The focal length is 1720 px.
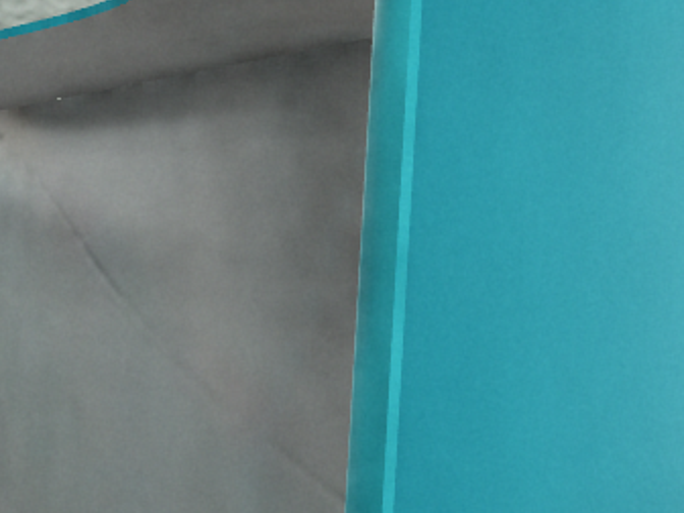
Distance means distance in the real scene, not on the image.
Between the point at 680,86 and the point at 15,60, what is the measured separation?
0.159 metres

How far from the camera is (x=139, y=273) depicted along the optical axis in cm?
30.7

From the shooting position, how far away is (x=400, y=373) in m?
0.118

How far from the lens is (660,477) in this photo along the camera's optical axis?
0.500 ft

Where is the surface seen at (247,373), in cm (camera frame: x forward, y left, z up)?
(28.5, 1.6, -1.9)

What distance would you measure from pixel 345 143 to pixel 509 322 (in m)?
0.146

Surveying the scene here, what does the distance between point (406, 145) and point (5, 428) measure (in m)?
0.228

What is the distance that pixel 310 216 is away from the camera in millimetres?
278

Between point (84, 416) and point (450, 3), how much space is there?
205 millimetres

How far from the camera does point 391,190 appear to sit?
0.388 ft

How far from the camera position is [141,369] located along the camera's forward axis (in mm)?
304

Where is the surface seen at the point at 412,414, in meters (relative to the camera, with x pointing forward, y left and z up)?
(0.120, -0.005, -0.011)

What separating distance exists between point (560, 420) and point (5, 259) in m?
0.216

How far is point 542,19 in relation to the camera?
0.134 meters

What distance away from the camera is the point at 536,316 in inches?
5.27

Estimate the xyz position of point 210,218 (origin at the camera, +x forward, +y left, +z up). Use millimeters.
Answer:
(295, 23, 6)

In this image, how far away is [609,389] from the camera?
14.4cm
